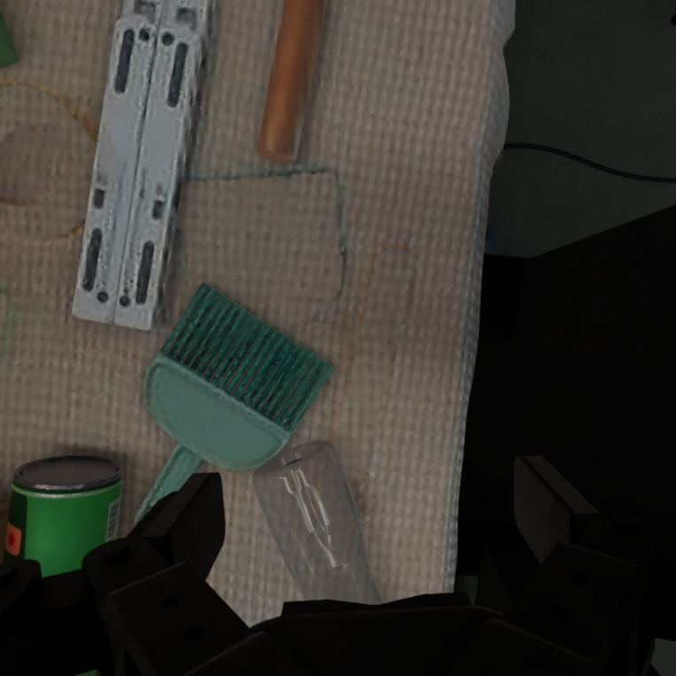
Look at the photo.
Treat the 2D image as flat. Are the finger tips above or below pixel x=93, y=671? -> above
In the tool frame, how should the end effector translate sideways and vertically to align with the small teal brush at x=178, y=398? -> 0.14 m left, 0.03 m down
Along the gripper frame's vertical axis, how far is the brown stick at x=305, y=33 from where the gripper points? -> 0.23 m up
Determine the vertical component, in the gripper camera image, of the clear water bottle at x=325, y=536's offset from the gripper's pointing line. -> 0.11 m down
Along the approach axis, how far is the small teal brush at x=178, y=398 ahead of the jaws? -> 0.23 m
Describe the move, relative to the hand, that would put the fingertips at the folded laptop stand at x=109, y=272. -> 0.19 m left, 0.07 m up, 0.23 m forward
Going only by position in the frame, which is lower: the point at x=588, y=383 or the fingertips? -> the fingertips
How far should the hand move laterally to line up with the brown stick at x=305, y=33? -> 0.04 m left
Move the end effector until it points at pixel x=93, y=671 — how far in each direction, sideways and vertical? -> 0.20 m left, 0.22 m down
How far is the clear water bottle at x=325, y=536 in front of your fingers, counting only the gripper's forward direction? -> 0.17 m
